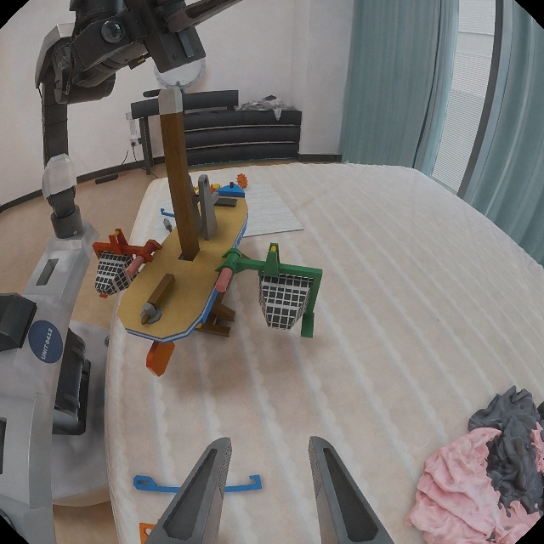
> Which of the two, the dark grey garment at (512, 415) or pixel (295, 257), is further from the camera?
pixel (295, 257)
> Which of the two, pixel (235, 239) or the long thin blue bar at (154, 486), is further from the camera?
pixel (235, 239)
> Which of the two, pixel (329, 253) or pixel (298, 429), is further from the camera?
pixel (329, 253)
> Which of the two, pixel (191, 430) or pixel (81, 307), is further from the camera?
pixel (81, 307)
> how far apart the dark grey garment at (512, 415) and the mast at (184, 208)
60.5 cm
